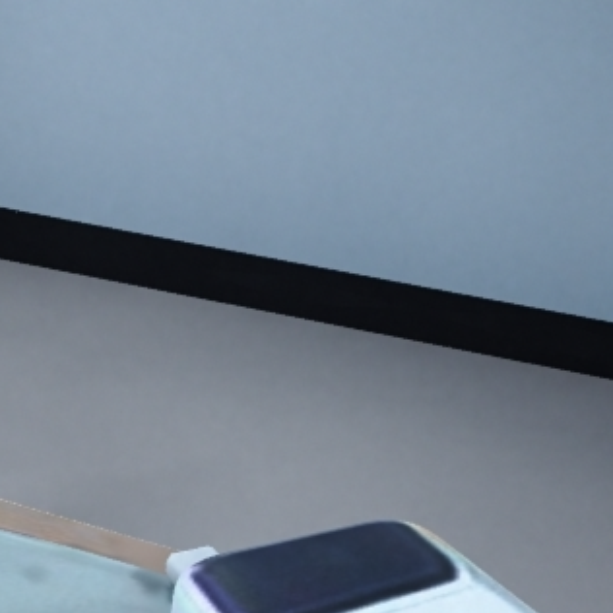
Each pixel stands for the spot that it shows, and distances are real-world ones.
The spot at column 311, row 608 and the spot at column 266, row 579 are 0.5 inches apart.
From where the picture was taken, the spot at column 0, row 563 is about 9.9 inches away.
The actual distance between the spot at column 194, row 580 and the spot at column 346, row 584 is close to 1.3 inches.
